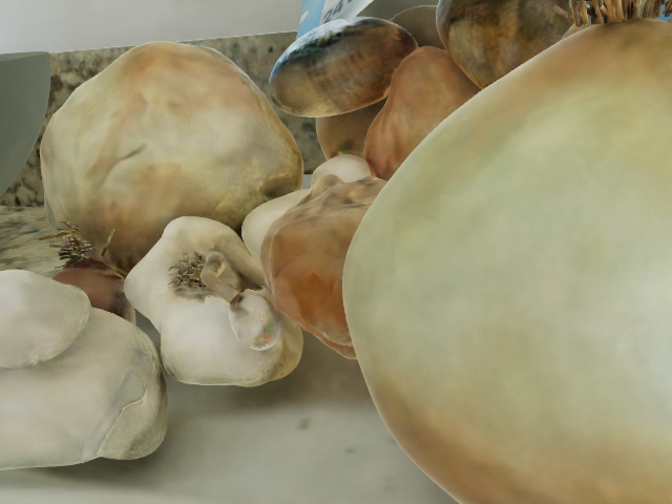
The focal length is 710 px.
Of the two, the surface at (87, 381) and the garlic bulb at (228, 327), the farther is the garlic bulb at (228, 327).
The garlic bulb at (228, 327) and the surface at (168, 349) are 0.017 metres apart.
Going straight from the surface at (66, 89) to the surface at (615, 30) covers 0.402 metres.
The surface at (432, 457) has a depth from the camera of 0.120 metres.
